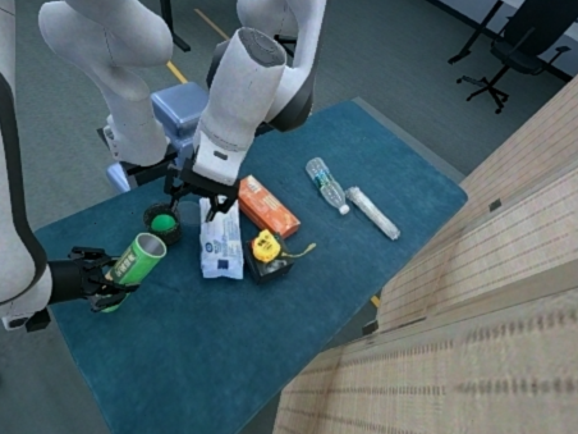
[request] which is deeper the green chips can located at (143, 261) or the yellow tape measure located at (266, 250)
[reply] the yellow tape measure
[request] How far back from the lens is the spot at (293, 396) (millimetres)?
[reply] 1024 mm
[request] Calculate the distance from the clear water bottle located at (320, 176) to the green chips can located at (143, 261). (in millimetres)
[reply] 629 mm
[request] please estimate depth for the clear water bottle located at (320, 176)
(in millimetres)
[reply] 952 mm
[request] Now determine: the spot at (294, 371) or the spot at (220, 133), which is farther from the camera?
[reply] the spot at (294, 371)
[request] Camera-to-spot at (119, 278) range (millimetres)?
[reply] 525 mm
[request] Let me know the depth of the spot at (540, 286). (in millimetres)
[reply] 322 mm
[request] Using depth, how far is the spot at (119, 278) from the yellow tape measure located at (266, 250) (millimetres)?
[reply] 330 mm
